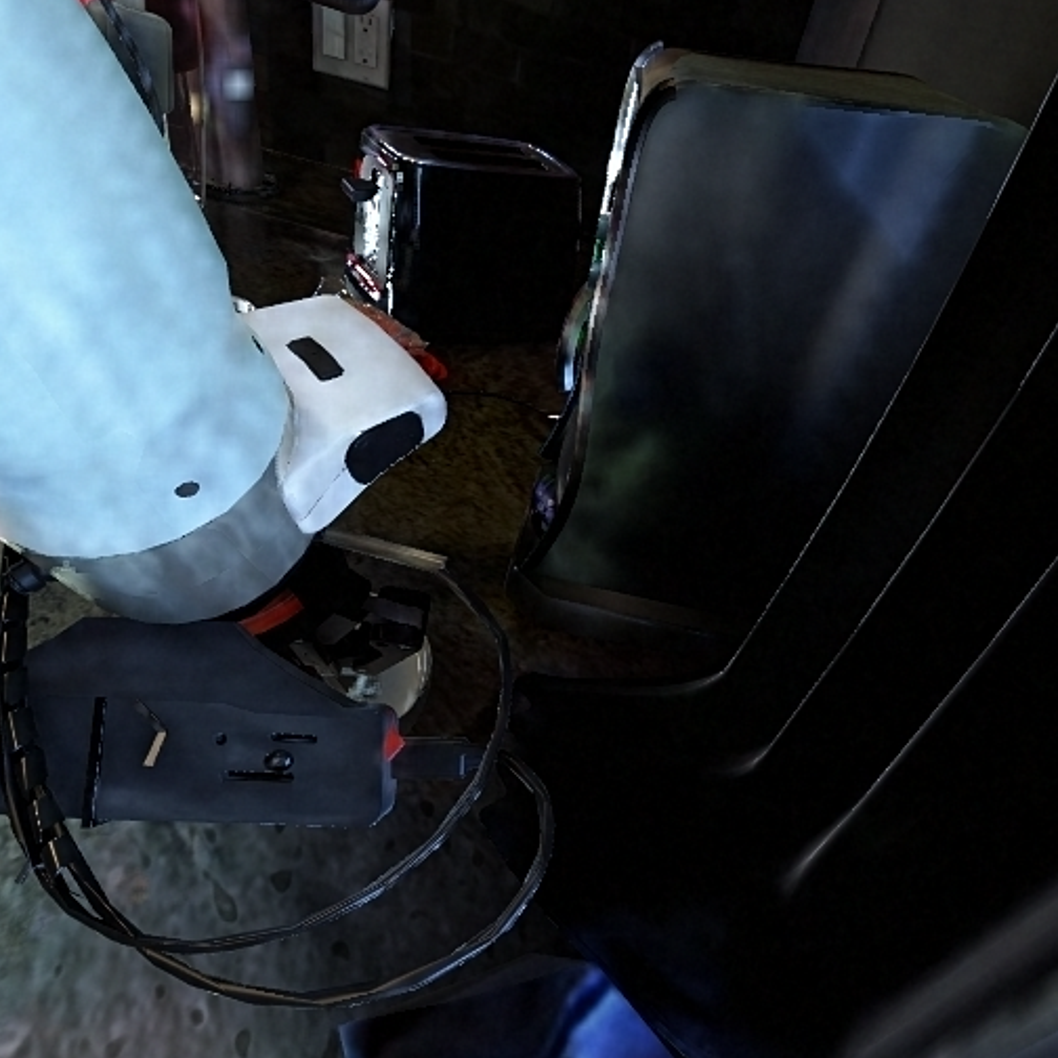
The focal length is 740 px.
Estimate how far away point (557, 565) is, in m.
0.533
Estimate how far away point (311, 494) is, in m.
0.231
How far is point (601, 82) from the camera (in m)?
1.164
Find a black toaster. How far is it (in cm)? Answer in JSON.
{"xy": [502, 269], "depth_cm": 83.4}
